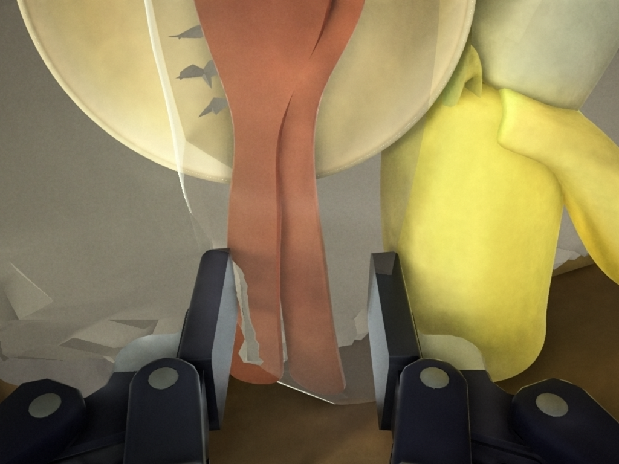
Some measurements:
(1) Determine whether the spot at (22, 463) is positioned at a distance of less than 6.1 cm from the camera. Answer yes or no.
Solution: No.
